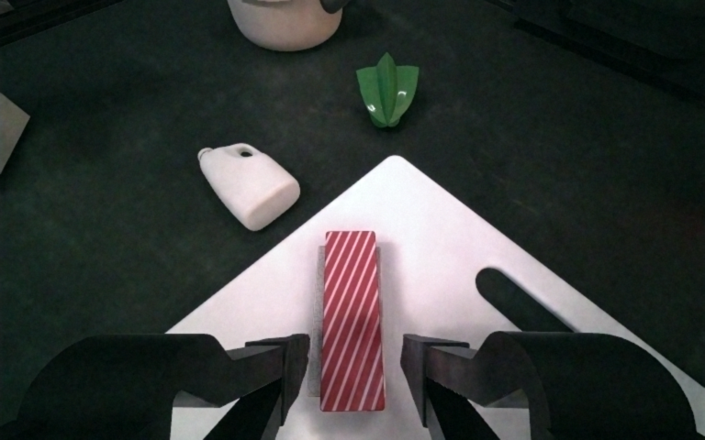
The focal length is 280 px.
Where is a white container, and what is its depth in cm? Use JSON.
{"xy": [244, 194], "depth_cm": 16.0}
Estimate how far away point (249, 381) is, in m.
0.066
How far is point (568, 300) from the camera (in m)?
0.156
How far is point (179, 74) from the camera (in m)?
0.252
